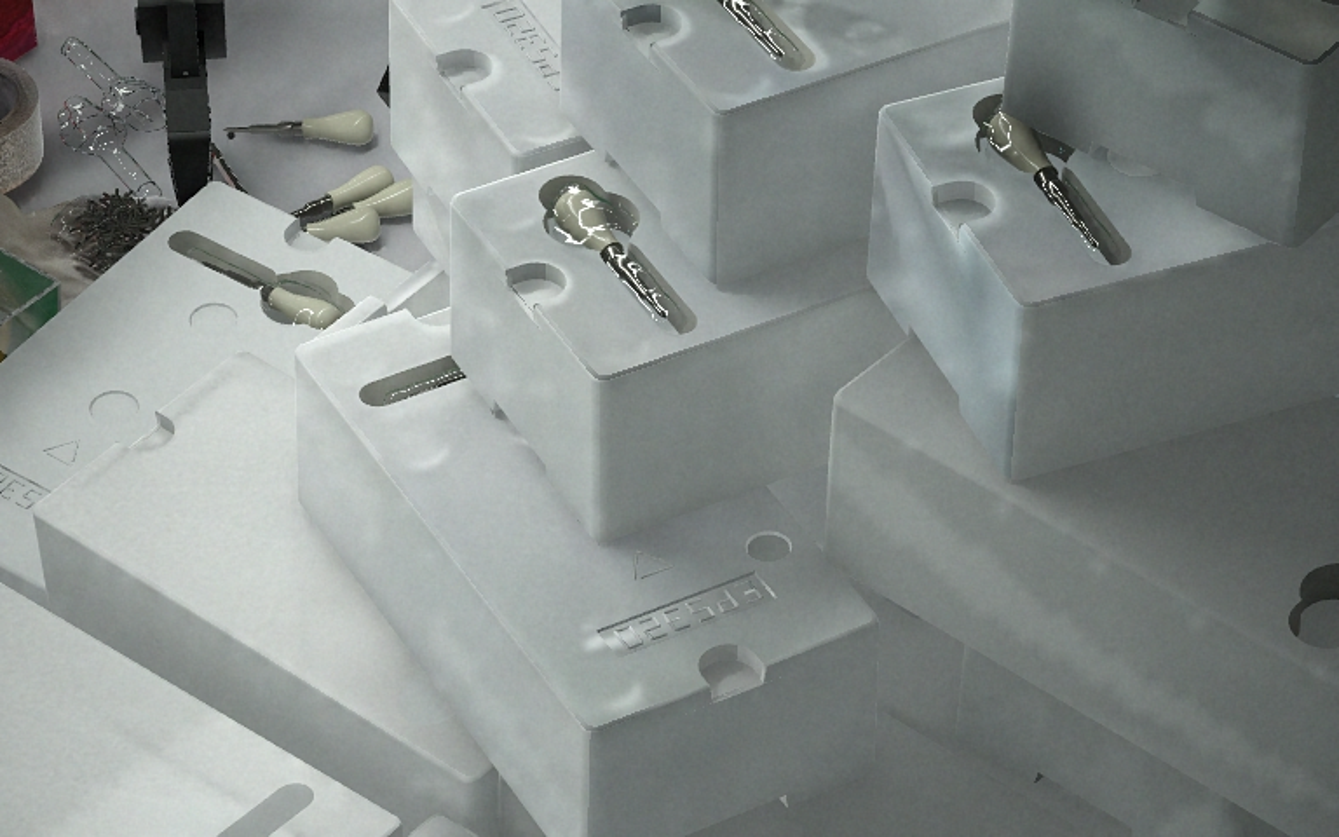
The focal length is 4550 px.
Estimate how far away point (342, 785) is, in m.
2.321
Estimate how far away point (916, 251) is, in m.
2.197
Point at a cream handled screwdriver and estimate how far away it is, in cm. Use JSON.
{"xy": [356, 129], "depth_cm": 304.6}
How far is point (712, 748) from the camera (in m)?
2.229
